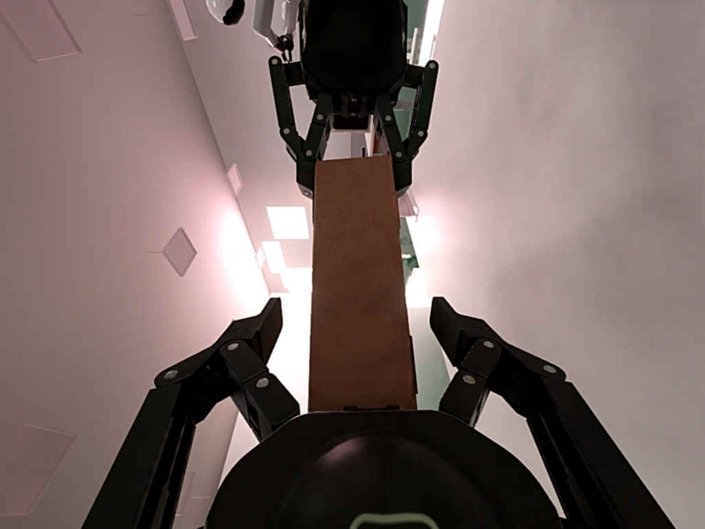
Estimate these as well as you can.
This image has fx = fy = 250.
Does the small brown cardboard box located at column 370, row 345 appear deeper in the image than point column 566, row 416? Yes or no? Yes.
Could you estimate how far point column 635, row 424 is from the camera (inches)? 7.7 in.
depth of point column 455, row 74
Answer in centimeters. 51.4 cm.
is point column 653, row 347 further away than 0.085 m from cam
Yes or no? Yes.
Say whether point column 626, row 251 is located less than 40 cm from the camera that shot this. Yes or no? Yes.
